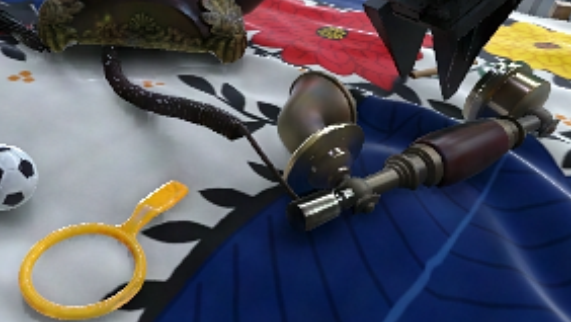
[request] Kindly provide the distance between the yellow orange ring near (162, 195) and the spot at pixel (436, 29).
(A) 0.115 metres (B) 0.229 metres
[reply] B
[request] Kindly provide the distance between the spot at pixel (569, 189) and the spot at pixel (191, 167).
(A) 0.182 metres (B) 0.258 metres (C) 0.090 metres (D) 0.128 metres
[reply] B
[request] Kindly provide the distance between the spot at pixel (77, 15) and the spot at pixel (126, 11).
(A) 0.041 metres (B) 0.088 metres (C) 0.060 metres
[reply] A
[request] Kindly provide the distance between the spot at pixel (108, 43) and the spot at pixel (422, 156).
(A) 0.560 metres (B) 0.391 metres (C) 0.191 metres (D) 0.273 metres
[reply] D
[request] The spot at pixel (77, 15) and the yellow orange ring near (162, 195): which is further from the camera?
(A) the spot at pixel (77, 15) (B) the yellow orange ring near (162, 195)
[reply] A
